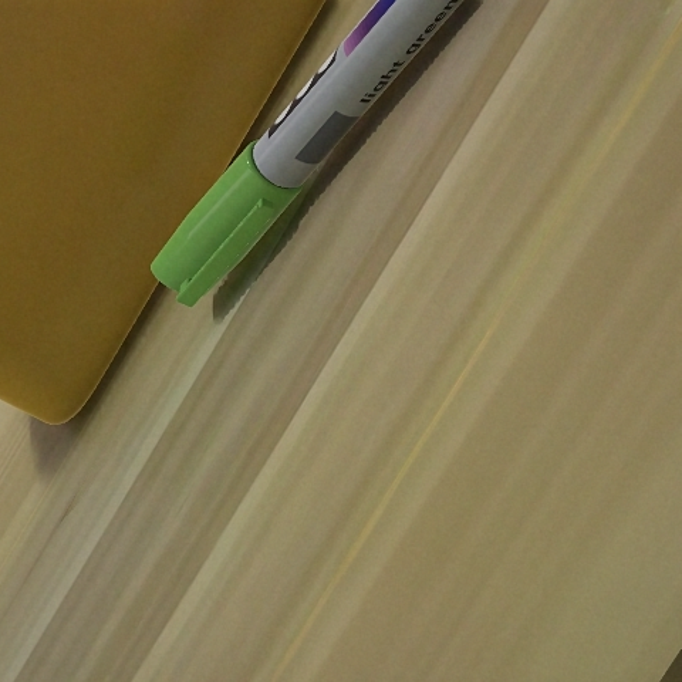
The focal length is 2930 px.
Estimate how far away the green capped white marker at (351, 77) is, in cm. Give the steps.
Physical size ≈ 1.2 cm
Edges: (329, 58), (376, 99)
Size in pixels = √((376 − 329)² + (99 − 58)²) = 62 px
Depth = focal length × physical size ÷ size in pixels = 2930 × 1.2 ÷ 62 = 56.7 cm
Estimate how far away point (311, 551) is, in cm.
45.1
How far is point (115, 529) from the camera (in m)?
0.571
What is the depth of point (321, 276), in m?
0.526
